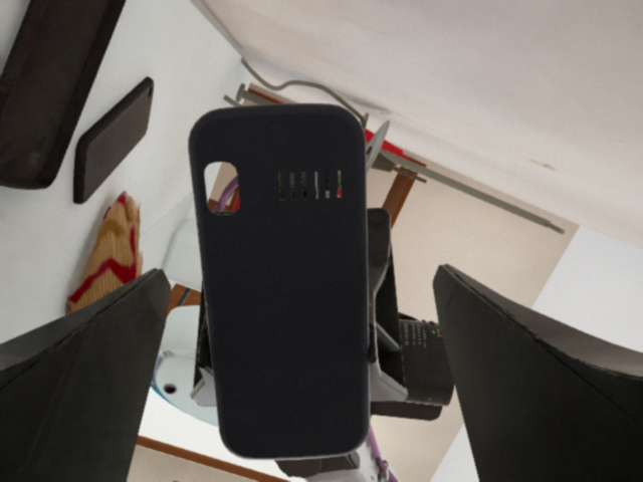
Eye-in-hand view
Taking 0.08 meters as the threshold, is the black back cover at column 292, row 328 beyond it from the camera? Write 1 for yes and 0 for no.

1

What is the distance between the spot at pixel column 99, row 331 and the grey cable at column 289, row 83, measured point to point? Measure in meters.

Approximately 0.709 meters

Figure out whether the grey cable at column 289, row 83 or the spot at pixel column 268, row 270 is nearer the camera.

The spot at pixel column 268, row 270

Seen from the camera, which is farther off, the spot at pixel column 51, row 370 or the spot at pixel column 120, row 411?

The spot at pixel column 120, row 411

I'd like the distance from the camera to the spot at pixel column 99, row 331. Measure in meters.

Approximately 0.106 meters

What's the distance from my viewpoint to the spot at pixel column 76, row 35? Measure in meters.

Approximately 0.229 meters

